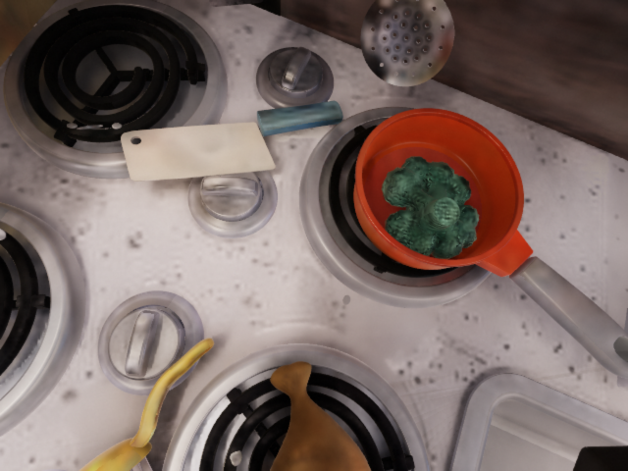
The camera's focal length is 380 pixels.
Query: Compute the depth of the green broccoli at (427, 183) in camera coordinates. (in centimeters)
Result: 20.6 cm
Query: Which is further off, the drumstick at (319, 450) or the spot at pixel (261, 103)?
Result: the spot at pixel (261, 103)
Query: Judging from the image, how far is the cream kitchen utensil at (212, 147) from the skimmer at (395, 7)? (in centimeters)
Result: 12.5 cm
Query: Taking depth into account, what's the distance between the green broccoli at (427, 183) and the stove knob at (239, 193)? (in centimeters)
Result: 10.6 cm
